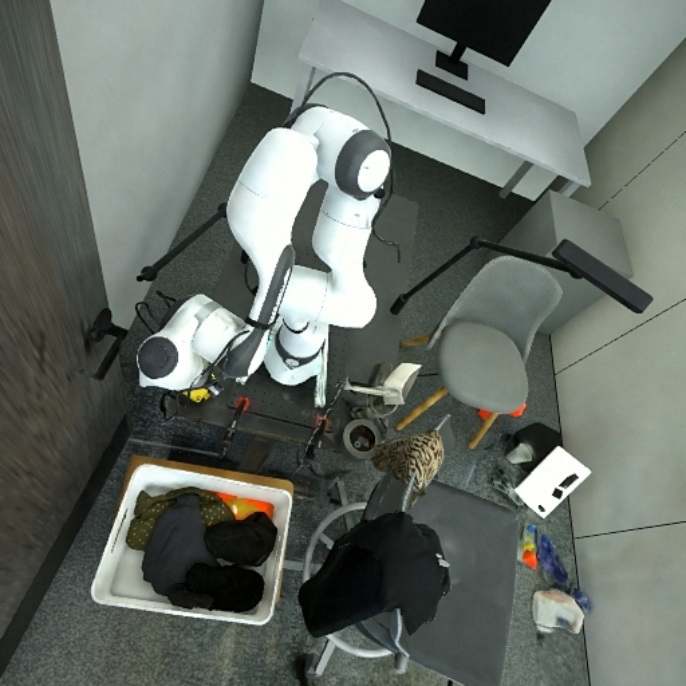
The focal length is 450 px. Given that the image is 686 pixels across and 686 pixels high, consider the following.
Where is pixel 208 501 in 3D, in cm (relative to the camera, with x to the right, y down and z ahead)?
(-35.0, 41.3, 117.8)

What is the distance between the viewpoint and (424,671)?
1.82 m

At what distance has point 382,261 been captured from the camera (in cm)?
164.7

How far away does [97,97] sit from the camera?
1.12 metres

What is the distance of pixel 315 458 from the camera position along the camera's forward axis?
6.858 ft

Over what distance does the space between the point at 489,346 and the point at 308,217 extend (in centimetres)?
105.5

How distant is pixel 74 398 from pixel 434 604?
93.3 cm

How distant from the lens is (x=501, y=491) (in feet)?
7.57

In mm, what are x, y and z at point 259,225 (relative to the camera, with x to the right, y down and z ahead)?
(-133, -186, 718)

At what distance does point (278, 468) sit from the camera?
6.607 ft

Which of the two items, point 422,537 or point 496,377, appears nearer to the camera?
point 422,537

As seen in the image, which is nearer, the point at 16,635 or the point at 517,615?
the point at 16,635

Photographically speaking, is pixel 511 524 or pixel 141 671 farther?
pixel 141 671

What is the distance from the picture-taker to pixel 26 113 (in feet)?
1.86

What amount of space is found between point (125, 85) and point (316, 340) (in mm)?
908

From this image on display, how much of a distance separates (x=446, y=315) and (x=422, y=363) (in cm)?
55.5

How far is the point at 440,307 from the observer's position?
9.216 ft
